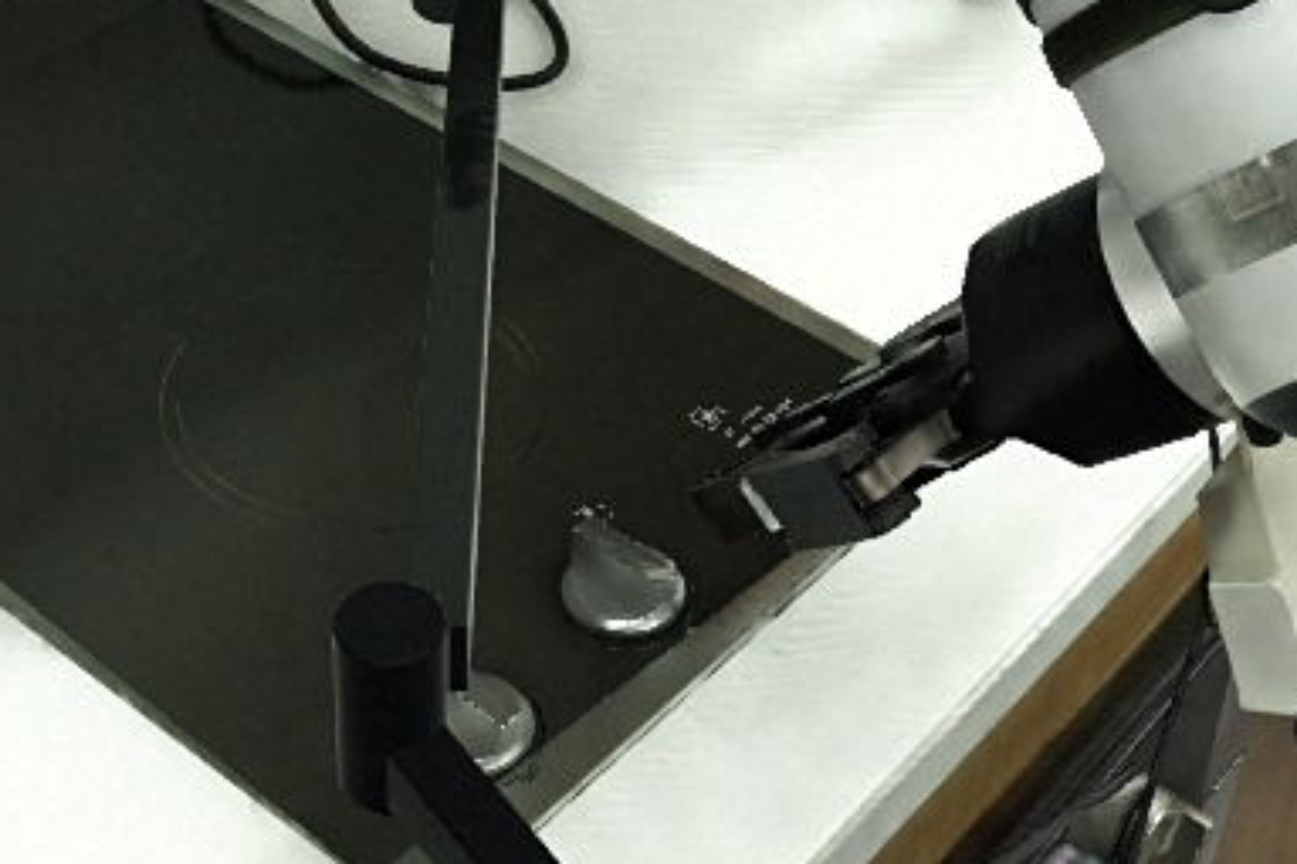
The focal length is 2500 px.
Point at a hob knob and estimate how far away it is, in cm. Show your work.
Pixel: (597, 574)
Edges: (572, 562), (673, 616)
Size in pixels = sqrt((673 - 572)^2 + (616 - 562)^2) = 115 px
Real size ≈ 3.9 cm
Distance = focal length * real size / size in pixels = 2500 * 3.9 / 115 = 84.8 cm
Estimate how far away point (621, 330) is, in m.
0.96
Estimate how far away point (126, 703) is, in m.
0.81
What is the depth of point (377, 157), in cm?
104.5
